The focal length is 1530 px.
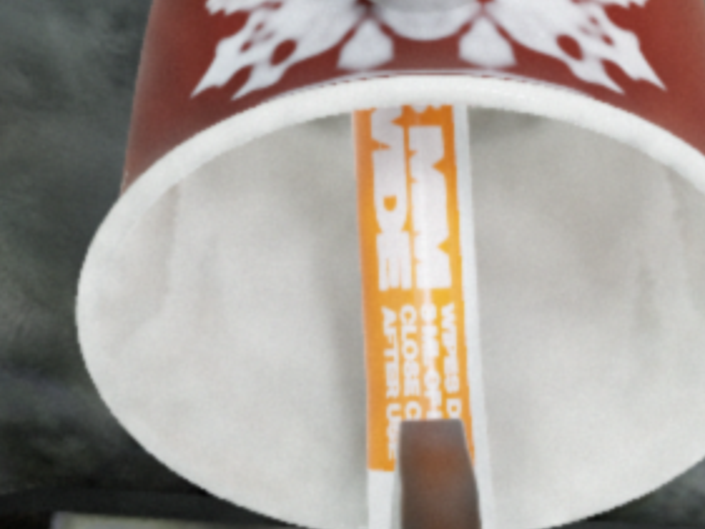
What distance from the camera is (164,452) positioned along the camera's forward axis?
21.8 cm

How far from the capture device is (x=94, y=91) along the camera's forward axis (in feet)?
0.954

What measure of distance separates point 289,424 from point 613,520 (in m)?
0.182

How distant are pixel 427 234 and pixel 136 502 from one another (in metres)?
0.186

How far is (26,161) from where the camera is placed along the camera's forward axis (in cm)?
30.5

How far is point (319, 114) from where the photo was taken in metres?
0.169

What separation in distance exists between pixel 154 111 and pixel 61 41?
0.301 feet

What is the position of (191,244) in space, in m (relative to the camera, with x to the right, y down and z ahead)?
(-0.025, -0.003, 0.239)

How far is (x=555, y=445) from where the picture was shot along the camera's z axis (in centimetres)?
23.3

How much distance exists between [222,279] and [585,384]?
60 mm

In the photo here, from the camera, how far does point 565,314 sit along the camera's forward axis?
0.248m

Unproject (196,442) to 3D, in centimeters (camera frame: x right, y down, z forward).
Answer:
(-2.3, 2.6, 22.3)

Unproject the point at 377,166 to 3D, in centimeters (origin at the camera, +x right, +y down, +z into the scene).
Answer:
(0.4, -1.4, 22.0)

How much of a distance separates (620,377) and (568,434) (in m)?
0.012

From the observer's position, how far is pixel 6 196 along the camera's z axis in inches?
12.30

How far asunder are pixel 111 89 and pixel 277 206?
48 millimetres

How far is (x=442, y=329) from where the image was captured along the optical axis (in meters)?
0.217

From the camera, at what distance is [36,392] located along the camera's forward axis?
0.360m
